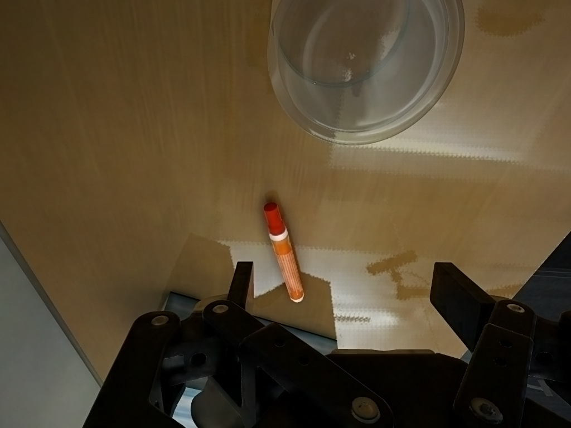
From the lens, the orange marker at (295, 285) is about 34.1 cm away.
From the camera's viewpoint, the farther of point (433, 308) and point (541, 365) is point (433, 308).
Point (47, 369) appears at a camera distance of 43.6 cm.
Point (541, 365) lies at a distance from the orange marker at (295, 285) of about 24.3 cm.
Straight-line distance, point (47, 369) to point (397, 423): 51.9 cm.
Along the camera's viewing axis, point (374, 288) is 36.9 cm out.
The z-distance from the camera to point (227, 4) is 19.6 cm.
